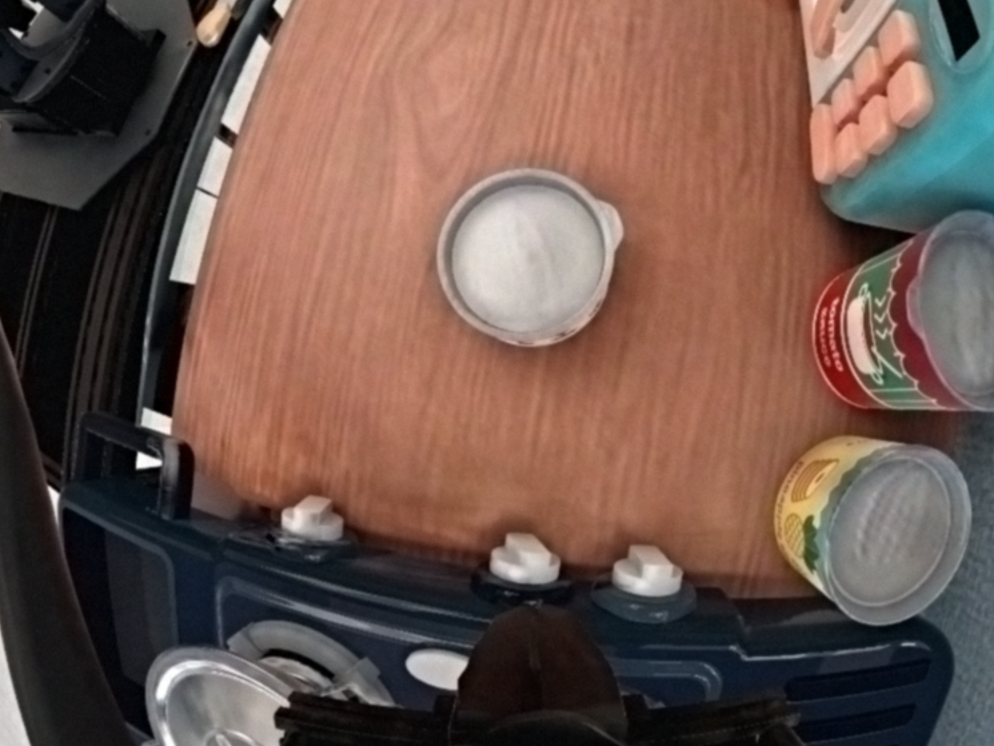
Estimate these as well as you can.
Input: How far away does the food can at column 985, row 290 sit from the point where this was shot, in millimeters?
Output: 133
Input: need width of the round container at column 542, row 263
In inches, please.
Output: 2.6
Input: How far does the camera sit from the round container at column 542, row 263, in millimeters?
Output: 202
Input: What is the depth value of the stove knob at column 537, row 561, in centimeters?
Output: 17.9
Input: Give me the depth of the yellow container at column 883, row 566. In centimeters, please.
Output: 14.6
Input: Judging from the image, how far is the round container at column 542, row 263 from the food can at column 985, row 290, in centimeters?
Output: 16.5
